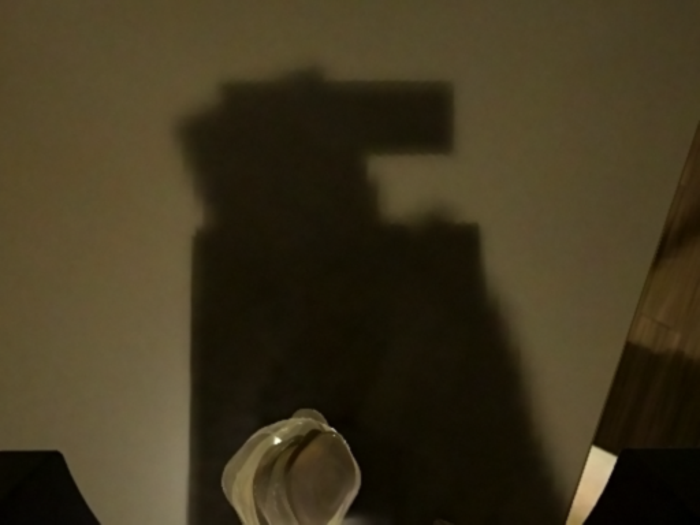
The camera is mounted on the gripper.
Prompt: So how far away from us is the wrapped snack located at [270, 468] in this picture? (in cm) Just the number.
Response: 11.9

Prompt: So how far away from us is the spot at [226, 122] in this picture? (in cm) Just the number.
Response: 15.9

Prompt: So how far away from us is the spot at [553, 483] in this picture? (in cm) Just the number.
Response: 15.7

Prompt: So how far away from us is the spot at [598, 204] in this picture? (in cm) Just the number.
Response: 17.2

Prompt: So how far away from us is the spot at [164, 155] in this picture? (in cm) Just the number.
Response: 15.5

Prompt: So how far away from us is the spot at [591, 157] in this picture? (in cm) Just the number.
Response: 17.5

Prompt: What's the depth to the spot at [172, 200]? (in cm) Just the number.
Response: 15.3

